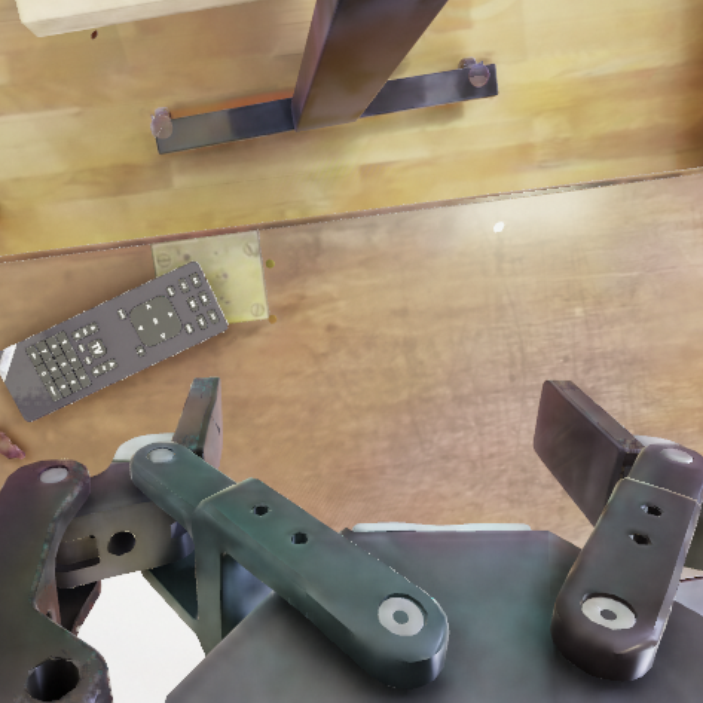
**Need to know: does aligning with the remote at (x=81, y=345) require a leftward move of the jaws? Write 1 for yes and 0 for no.**
1

**How far are the pincers' tips from the point at (x=642, y=354)? Round it.**
Estimated at 39 cm.

**Tell me how much farther the gripper must advance to line up with the remote. Round it.**
Still 24 cm.

**Estimate how much forward motion is left before the fingertips come level with the point at (x=24, y=266). Round it.**
28 cm or so.

**Do we move right or left to line up with the point at (x=24, y=266)?**
Left, I think.

